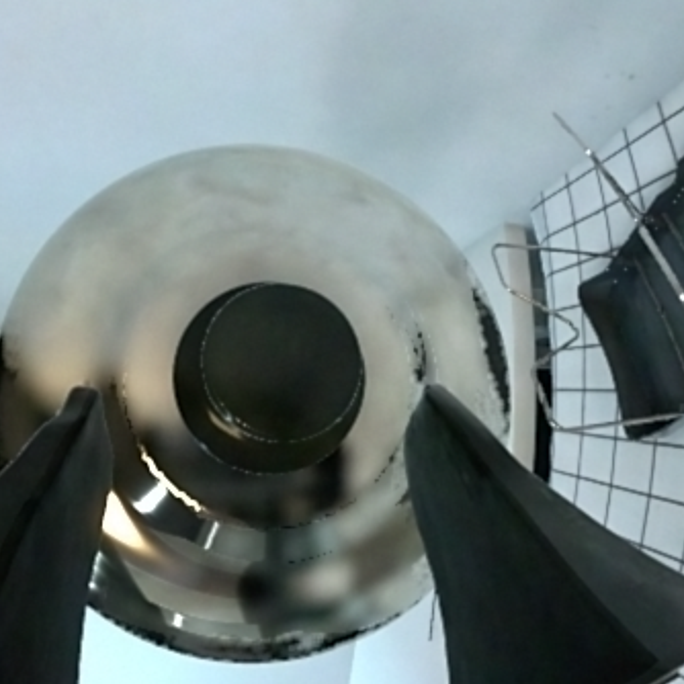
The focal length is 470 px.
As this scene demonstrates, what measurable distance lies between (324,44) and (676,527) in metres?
0.41

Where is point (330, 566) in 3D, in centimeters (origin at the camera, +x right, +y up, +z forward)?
(-0.1, -6.6, 13.1)

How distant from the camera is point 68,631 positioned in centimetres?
5.6

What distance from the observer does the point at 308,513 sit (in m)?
0.13

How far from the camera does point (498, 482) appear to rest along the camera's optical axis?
70 millimetres

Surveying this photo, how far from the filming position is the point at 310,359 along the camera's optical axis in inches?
4.12

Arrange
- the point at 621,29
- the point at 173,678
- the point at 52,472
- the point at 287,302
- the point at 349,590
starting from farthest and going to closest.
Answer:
1. the point at 173,678
2. the point at 621,29
3. the point at 349,590
4. the point at 287,302
5. the point at 52,472

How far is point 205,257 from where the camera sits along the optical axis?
0.13 meters

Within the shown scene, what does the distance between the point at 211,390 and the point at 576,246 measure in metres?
0.43

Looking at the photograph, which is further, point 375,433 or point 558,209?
point 558,209

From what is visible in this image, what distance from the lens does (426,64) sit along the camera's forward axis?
287 mm

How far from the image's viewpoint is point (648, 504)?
1.008 feet

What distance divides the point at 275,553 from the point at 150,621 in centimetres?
4.6

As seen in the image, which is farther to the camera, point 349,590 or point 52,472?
point 349,590

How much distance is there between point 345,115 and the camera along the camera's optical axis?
0.35 metres

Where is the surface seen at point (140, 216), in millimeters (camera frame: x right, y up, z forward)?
(-63, 41, 138)

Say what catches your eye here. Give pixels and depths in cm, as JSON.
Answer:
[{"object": "black rack", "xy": [664, 310], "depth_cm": 30.9}]
